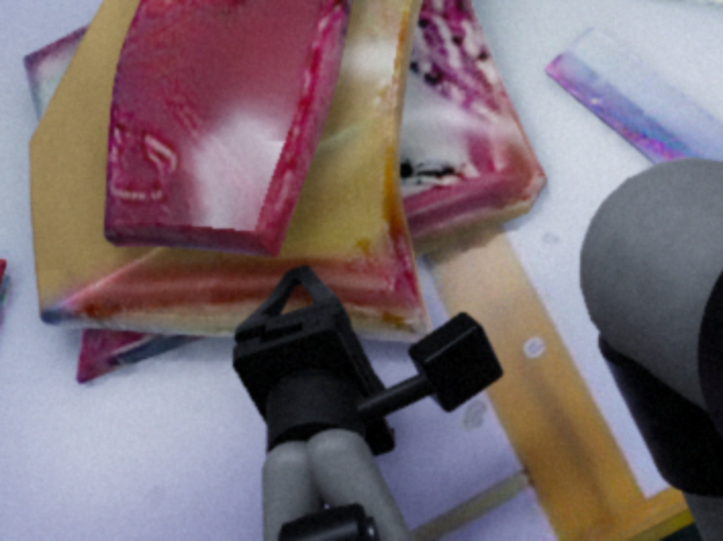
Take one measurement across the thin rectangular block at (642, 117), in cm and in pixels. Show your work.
True size ≈ 4.6 cm
Endpoints: (625, 140), (669, 83)
Size in pixels = √((669 - 625)² + (140 - 83)²) = 72 px
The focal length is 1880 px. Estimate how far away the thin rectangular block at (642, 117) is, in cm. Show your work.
Distance = focal length × true size / size in pixels = 1880 × 4.6 / 72 = 120.1 cm
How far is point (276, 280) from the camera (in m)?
1.179
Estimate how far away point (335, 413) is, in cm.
105.4
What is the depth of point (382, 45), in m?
1.188
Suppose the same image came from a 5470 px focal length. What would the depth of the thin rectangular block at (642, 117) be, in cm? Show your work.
Distance = focal length × true size / size in pixels = 5470 × 4.6 / 72 = 349.5 cm
